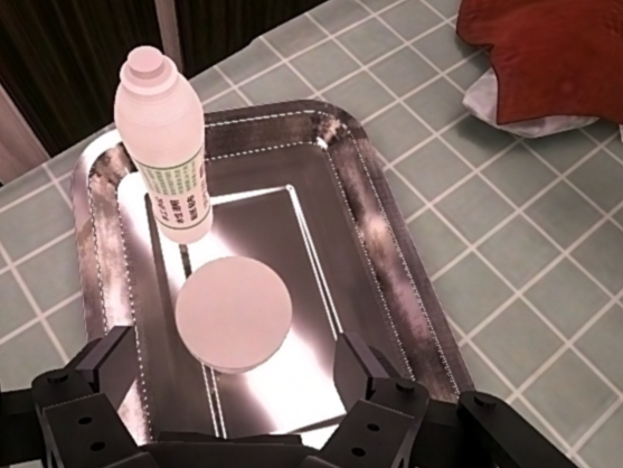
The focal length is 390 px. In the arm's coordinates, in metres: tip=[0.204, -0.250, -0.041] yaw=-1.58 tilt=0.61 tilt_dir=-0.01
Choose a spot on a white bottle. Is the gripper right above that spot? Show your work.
White bottle: pixel (167, 166)
Spot straight below the gripper: (236, 356)
Gap right in the image ≈ -0.032 m
Gap up in the image ≈ 0.071 m
Image right, in the arm's axes = (cos(yaw), sin(yaw)) = (cos(-1.58), sin(-1.58)) = (-0.009, -1.000)
Image up, in the arm's axes = (-sin(yaw), cos(yaw)) = (1.000, -0.009)
Move = gap right · image right + gap up · image up = -0.032 · (-0.009, -1.000) + 0.071 · (1.000, -0.009) = (0.071, 0.031) m
Goal = tip + move = (0.204, -0.250) + (0.071, 0.031) = (0.275, -0.219) m
Length of the move = √(0.071² + 0.031²) = 0.077 m
Lined up (within 0.02 m)? 0.077 ≥ 0.02, so no
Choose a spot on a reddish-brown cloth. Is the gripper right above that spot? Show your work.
Reddish-brown cloth: pixel (583, 68)
Spot straight below the gripper: (236, 356)
Gap right in the image ≈ 0.219 m
Gap up in the image ≈ 0.196 m
Image right, in the arm's axes = (cos(yaw), sin(yaw)) = (cos(-1.58), sin(-1.58)) = (-0.009, -1.000)
Image up, in the arm's axes = (-sin(yaw), cos(yaw)) = (1.000, -0.009)
Move = gap right · image right + gap up · image up = 0.219 · (-0.009, -1.000) + 0.196 · (1.000, -0.009) = (0.194, -0.221) m
Goal = tip + move = (0.204, -0.250) + (0.194, -0.221) = (0.398, -0.471) m
Length of the move = √(0.194² + (-0.221)²) = 0.294 m
Lined up (within 0.02 m)? 0.294 ≥ 0.02, so no
